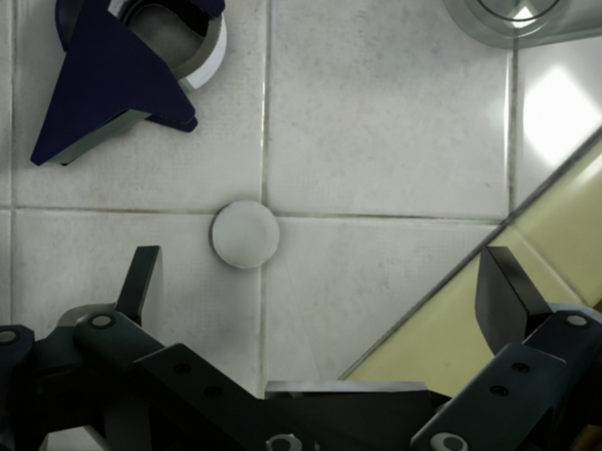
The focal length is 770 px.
Going 0.21 m along the direction the fingers point: short of the small white cap at x=233, y=231 still?
(A) Yes
(B) No
(B)
What planar nudge makes the fingers point straight at the surface at x=213, y=107?
(A) 0.037 m to the right and 0.009 m up
(B) 0.037 m to the left and 0.009 m up
(B)
gripper pushed 0.09 m where it points... still short of the surface at x=549, y=135?
(A) Yes
(B) No
(A)
Current distance from fingertips to the surface at x=80, y=26?
(A) 0.125 m
(B) 0.525 m
(C) 0.256 m
(D) 0.061 m
(A)
How far do the fingertips need to slide left or right to match up with the small white cap at x=233, y=231?
(A) 0.029 m to the left
(B) 0.029 m to the right
(A)
What forward advance puts the fingertips level with the surface at x=213, y=107?
(A) 0.072 m
(B) 0.040 m
(C) 0.129 m
(C)
Do I correct left or right to get aligned with the surface at x=549, y=135?
(A) left
(B) right
(B)
